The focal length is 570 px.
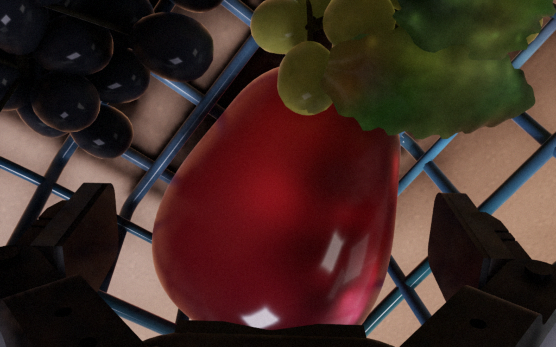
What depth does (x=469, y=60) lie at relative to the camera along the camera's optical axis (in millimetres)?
128

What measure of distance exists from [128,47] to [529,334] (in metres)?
0.122

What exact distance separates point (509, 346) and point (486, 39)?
0.073 meters

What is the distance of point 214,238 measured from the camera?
0.143m

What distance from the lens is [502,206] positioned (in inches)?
8.78

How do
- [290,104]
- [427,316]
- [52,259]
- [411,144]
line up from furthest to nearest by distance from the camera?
[411,144] → [427,316] → [290,104] → [52,259]

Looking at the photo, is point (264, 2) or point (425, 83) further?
point (264, 2)

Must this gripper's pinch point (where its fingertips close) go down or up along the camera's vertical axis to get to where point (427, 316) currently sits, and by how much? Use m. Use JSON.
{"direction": "down", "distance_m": 0.033}

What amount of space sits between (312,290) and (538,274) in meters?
0.055

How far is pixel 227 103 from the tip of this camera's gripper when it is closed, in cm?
4.6

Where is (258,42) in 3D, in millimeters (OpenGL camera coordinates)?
(-5, 38, -162)

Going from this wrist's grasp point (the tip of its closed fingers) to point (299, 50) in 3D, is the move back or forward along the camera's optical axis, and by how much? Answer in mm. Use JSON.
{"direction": "back", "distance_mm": 19}

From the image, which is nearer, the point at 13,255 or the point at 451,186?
the point at 13,255

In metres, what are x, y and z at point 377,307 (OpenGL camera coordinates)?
(0.032, -0.044, -0.184)

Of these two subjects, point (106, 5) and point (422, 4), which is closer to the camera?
point (422, 4)

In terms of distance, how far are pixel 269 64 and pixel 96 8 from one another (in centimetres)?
5.7

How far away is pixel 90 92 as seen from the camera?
14.6cm

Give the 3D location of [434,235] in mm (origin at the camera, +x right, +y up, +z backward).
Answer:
(42, -16, -150)

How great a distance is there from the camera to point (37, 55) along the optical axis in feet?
0.464

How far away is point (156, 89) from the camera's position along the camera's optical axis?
0.181m

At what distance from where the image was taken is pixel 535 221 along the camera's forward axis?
0.751ft

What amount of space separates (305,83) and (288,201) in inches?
1.17

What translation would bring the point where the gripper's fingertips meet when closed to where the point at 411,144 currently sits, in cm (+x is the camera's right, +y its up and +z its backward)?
(4.8, 2.1, -3.8)

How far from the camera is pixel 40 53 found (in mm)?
140

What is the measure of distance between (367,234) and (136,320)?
2.90 inches

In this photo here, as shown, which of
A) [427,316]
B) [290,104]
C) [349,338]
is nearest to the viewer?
[349,338]

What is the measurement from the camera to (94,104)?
0.148m
